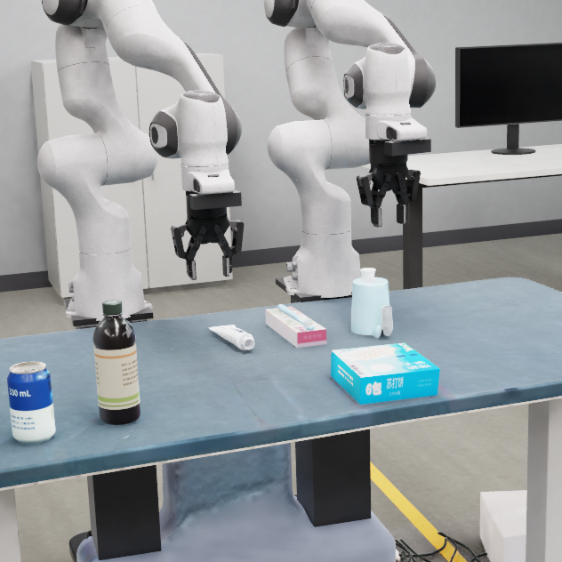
depth from camera for the white toothpaste tube @ (x=245, y=341)
approximately 7.1 feet
depth from camera for the blue box @ (x=417, y=379)
approximately 6.1 feet
depth from camera for the light blue cup @ (x=372, y=313)
approximately 7.3 feet
depth from camera for point (x=202, y=188)
approximately 6.6 feet
depth from camera for the dark brown bottle @ (x=114, y=376)
approximately 5.8 feet
